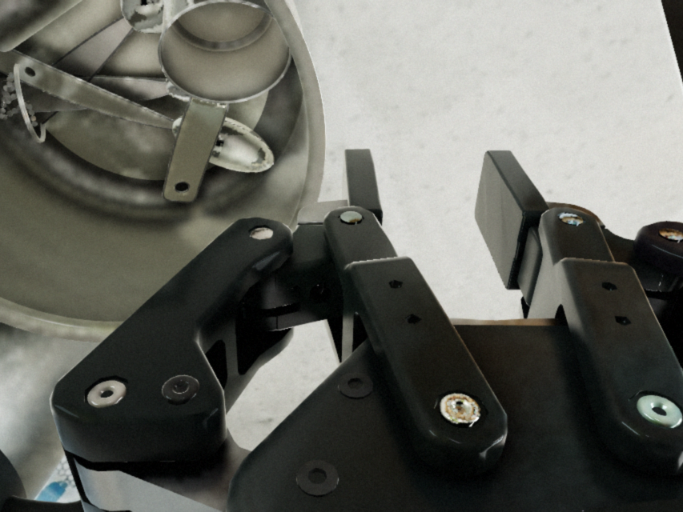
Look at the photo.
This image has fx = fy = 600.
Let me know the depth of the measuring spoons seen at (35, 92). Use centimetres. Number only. 28.0
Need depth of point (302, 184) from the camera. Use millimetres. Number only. 215
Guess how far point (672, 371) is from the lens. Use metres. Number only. 0.083
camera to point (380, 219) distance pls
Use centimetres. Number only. 13.3
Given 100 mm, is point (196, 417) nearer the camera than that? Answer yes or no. yes
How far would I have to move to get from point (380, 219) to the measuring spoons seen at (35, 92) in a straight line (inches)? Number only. 8.9
